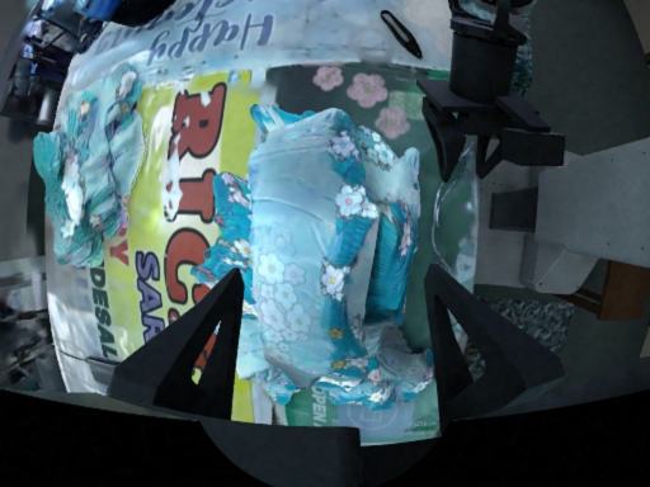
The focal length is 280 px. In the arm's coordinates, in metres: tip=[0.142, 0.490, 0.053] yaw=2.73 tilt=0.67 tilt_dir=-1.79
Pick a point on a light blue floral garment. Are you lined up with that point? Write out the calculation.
Light blue floral garment: at (307, 204)
Spot straight below the gripper: (345, 257)
Error right in the picture ≈ -0.028 m
Error up in the picture ≈ 0.036 m
Picture right, in the arm's axes = (cos(yaw), sin(yaw)) = (cos(2.73), sin(2.73)) = (-0.916, 0.400)
Picture up, in the arm's axes = (-sin(yaw), cos(yaw)) = (-0.400, -0.916)
Move = error right × picture right + error up × picture up = -0.028 × (-0.916, 0.400) + 0.036 × (-0.400, -0.916) = (0.011, -0.044) m
Goal = tip + move = (0.142, 0.490) + (0.011, -0.044) = (0.153, 0.446) m
Distance to move = √(0.011² + (-0.044)²) = 0.045 m
Lined up (within 0.02 m)? 0.045 ≥ 0.02, so no
